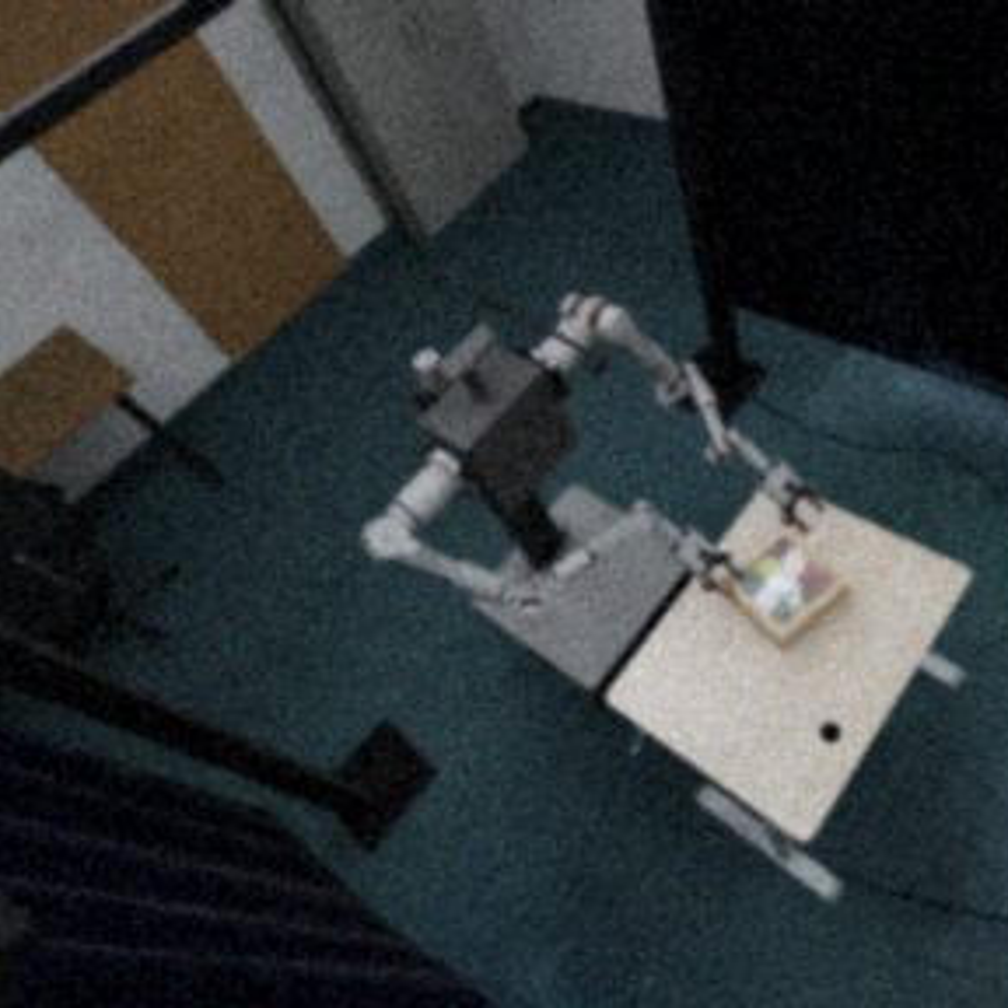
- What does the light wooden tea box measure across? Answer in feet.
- 0.8ft
